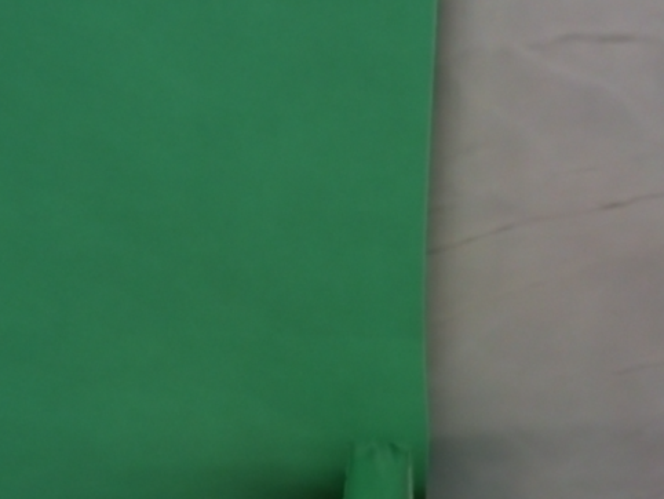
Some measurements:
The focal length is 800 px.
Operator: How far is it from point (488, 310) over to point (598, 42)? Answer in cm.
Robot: Approximately 4.1cm.
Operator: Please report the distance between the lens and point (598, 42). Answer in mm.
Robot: 78mm.
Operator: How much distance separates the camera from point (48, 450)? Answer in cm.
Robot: 11.8cm or so.
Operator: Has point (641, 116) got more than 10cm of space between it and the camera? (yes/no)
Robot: no
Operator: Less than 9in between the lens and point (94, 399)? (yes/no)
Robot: yes
